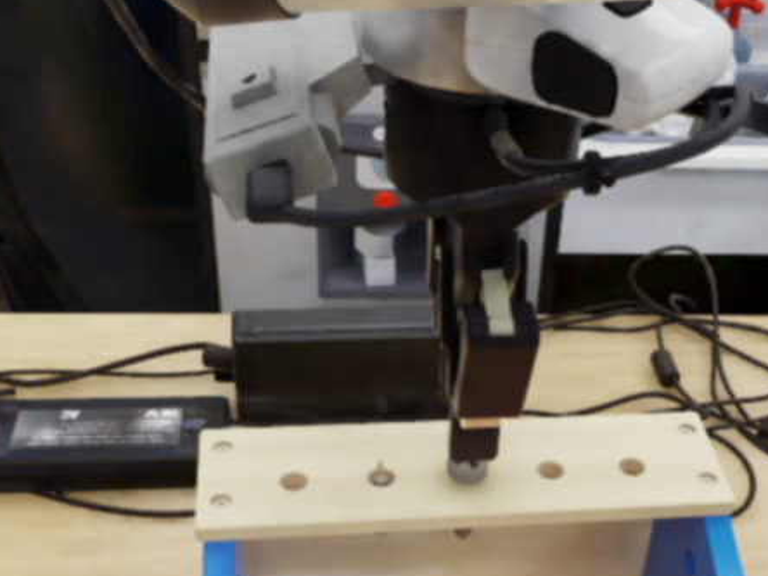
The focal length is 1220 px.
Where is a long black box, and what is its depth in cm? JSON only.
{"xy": [274, 376], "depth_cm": 75.7}
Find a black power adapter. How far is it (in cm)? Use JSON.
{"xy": [139, 436], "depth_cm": 72.5}
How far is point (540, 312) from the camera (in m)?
1.090
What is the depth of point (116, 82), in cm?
128.0
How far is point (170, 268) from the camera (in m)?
1.463
